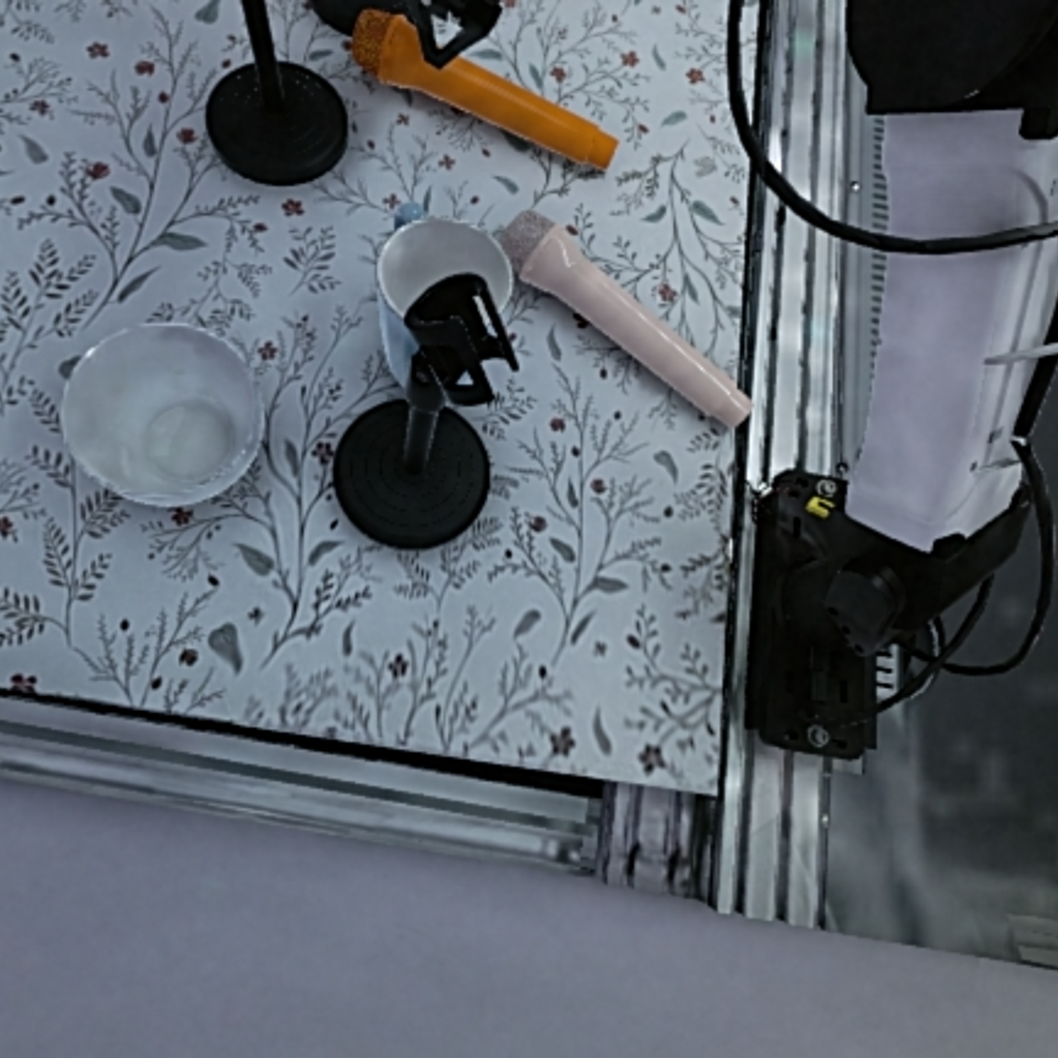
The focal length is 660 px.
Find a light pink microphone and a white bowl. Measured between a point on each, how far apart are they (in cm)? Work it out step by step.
Light pink microphone: at (547, 263), depth ≈ 49.9 cm
White bowl: at (157, 446), depth ≈ 46.2 cm
Offset in the image plane ≈ 31.1 cm
Depth offset = 49.9 − 46.2 = 3.7 cm
Distance = √(offset in the image plane² + depth offset²) = √(31.1² + 3.7²) = 31.3 cm
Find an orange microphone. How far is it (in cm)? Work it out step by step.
Position in the image: (510, 108)
Opposite edges: (355, 28), (606, 169)
Apparent span = √((606 − 355)² + (169 − 28)²) = 288 px
Physical span ≈ 23.1 cm
Depth = focal length × physical span / apparent span = 660 × 23.1 / 288 = 52.9 cm
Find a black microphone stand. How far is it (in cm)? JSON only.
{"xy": [417, 483], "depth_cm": 46.1}
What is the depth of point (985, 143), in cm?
22.2
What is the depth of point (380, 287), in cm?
39.4
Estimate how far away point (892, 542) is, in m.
0.34
